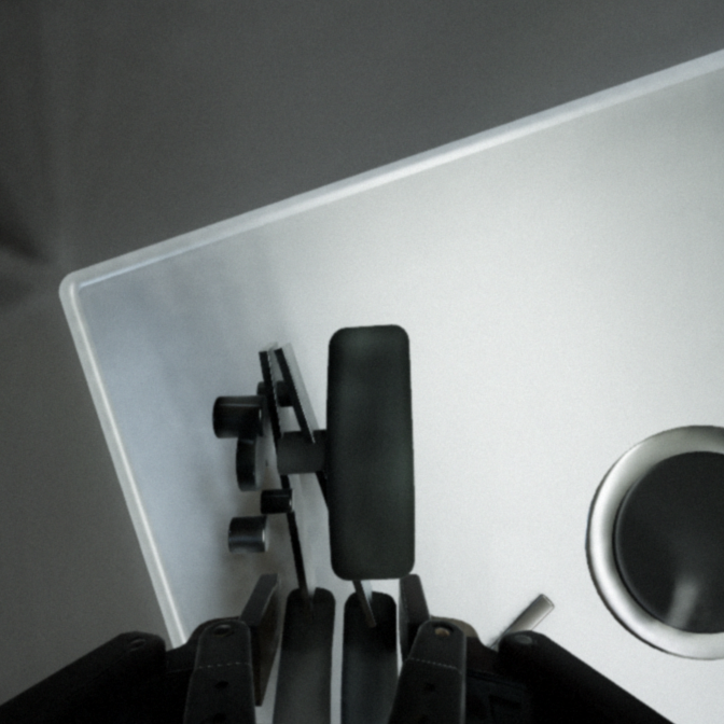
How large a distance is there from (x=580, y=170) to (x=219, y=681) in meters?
0.258

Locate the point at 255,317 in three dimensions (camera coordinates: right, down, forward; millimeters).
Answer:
(-53, -22, 236)

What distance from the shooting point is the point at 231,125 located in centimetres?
16.7

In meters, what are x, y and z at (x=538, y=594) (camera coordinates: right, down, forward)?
(0.086, 0.113, 0.226)

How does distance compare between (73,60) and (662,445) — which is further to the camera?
(662,445)

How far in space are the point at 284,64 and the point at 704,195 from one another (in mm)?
215

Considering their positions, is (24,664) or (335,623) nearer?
(24,664)

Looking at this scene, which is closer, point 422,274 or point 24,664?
point 24,664

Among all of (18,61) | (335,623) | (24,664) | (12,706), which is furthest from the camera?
(335,623)

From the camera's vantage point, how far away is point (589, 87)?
0.756 ft

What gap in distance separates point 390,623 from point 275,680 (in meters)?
0.123

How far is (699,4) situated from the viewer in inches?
7.65

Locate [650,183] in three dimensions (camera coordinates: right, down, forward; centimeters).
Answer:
(14.3, -8.8, 24.1)

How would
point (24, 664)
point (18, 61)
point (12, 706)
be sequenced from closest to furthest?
point (12, 706), point (18, 61), point (24, 664)

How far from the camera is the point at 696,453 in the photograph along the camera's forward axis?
0.230 metres

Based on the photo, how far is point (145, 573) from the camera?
0.717ft

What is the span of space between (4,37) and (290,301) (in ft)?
0.465

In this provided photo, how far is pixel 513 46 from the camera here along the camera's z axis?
179 mm

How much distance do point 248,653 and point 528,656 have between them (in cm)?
6.2

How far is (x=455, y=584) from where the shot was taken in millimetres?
227

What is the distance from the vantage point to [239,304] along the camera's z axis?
0.777 ft

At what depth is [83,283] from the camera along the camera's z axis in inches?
9.34

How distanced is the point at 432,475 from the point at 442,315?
7.9 centimetres
